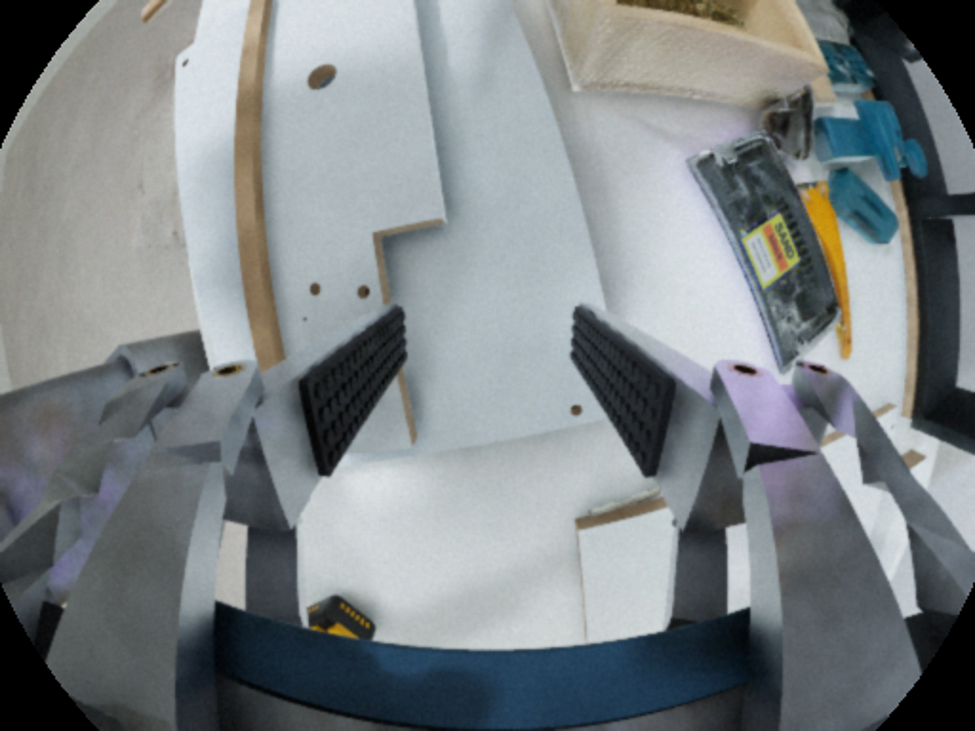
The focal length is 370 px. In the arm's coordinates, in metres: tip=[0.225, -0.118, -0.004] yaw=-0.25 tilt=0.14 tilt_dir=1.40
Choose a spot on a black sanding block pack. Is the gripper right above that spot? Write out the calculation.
Black sanding block pack: at (789, 299)
Where the gripper would land: (490, 319)
Offset right in the image: about 0.215 m
Offset up in the image: about 0.021 m
Image right, in the arm's axes = (cos(yaw), sin(yaw)) = (cos(-0.25), sin(-0.25)) = (0.969, -0.247)
Image up, in the arm's axes = (-sin(yaw), cos(yaw)) = (0.247, 0.969)
Move = offset right * image right + offset up * image up = 0.215 * (0.969, -0.247) + 0.021 * (0.247, 0.969) = (0.214, -0.033) m
Target = tip + move = (0.225, -0.118) + (0.214, -0.033) = (0.439, -0.151) m
Distance to move = sqrt(0.214^2 + (-0.033)^2) = 0.217 m
Lined up (within 0.02 m)? 0.217 >= 0.02, so no
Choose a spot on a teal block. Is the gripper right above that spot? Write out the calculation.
Teal block: at (848, 197)
Where the gripper would land: (490, 319)
Offset right in the image: about 0.285 m
Offset up in the image: about 0.112 m
Image right, in the arm's axes = (cos(yaw), sin(yaw)) = (cos(-0.25), sin(-0.25)) = (0.969, -0.247)
Image up, in the arm's axes = (-sin(yaw), cos(yaw)) = (0.247, 0.969)
Move = offset right * image right + offset up * image up = 0.285 * (0.969, -0.247) + 0.112 * (0.247, 0.969) = (0.304, 0.038) m
Target = tip + move = (0.225, -0.118) + (0.304, 0.038) = (0.529, -0.080) m
Distance to move = sqrt(0.304^2 + 0.038^2) = 0.306 m
Lined up (within 0.02 m)? 0.306 >= 0.02, so no
